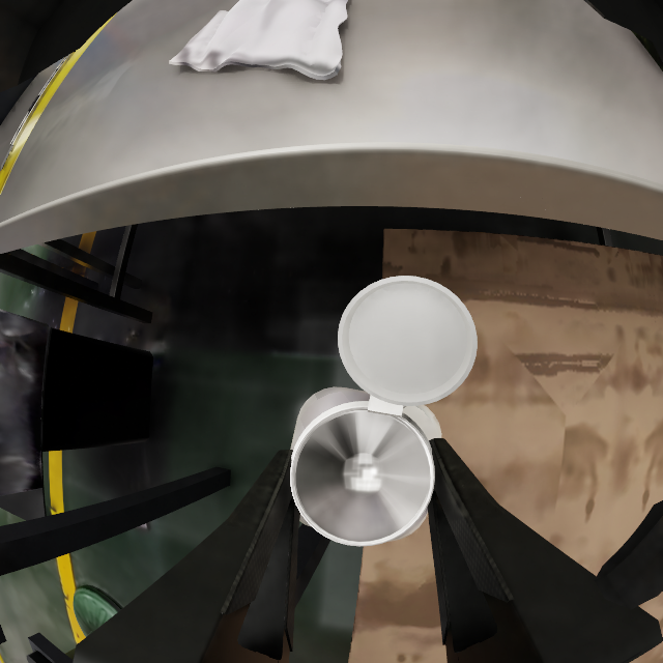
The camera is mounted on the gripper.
The depth of the white cloth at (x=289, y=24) is 120 millimeters.
In the gripper's frame, the white cloth's up/down displacement from the approach line is 152 millimeters up.
The lateral shift required before the jaws line up with the white cloth is 33 millimeters left.
